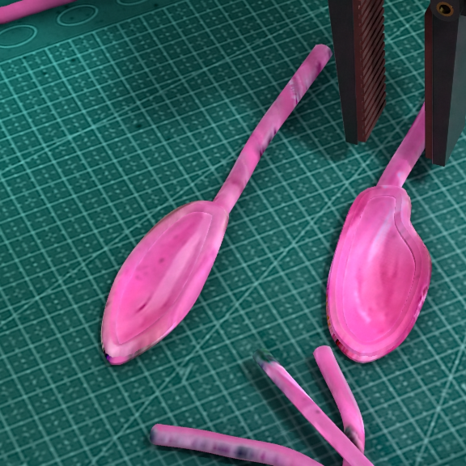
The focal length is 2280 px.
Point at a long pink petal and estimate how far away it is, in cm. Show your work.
Location: (376, 256)
Edges: (345, 218), (423, 241)
Size in the image = sqrt((423 - 345)^2 + (241 - 218)^2) = 81 px
Actual size: about 2.9 cm
Depth = focal length * actual size / size in the image = 2280 * 2.9 / 81 = 81.6 cm
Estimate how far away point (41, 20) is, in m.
0.898
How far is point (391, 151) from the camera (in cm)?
84.5
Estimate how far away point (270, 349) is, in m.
0.779
